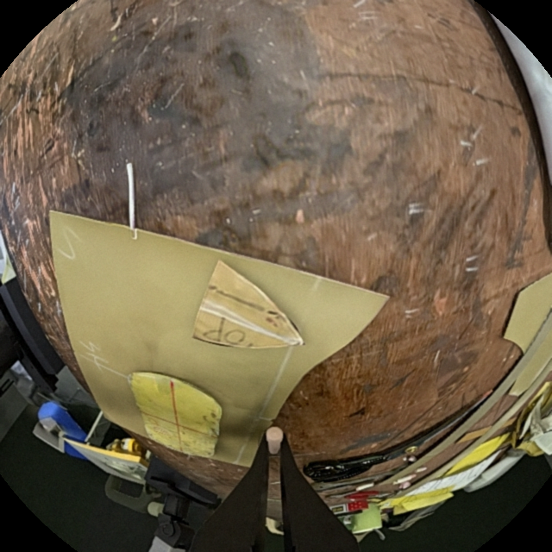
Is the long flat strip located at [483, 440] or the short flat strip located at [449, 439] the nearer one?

the short flat strip

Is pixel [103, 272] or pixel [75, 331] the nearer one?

pixel [103, 272]

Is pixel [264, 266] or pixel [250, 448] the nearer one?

pixel [264, 266]

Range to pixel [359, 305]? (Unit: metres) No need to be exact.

~0.13 m

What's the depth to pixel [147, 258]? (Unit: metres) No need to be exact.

~0.12 m

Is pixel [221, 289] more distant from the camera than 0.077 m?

yes

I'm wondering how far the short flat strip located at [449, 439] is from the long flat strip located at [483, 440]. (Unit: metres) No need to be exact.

~0.19 m

